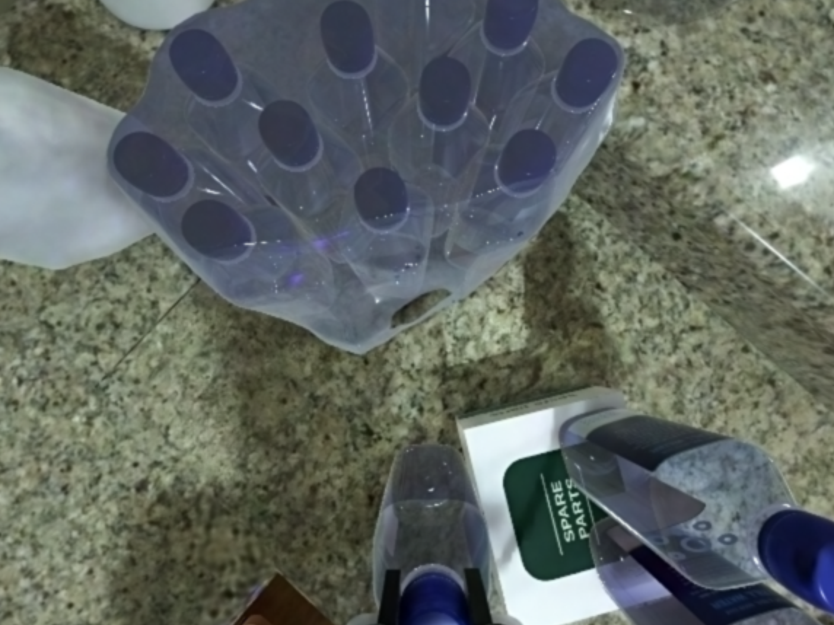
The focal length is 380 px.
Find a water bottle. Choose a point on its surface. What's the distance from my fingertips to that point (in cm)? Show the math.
Where the fingertips would meet: pixel (432, 591), depth ≈ 17.2 cm
Water bottle: pixel (681, 485), depth ≈ 17.3 cm
Forward = object depth - fingertip depth = 17.3 - 17.2 = 0.1 cm
Right of the fingertips ≈ 11.4 cm
Down from the fingertips ≈ -4.8 cm
Total distance = √(forward² + right² + down²) = √(0.1² + 11.4² + (-4.8)²) = 12.4 cm
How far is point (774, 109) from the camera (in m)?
0.282
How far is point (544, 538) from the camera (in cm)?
29.9
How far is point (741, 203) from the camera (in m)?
0.275
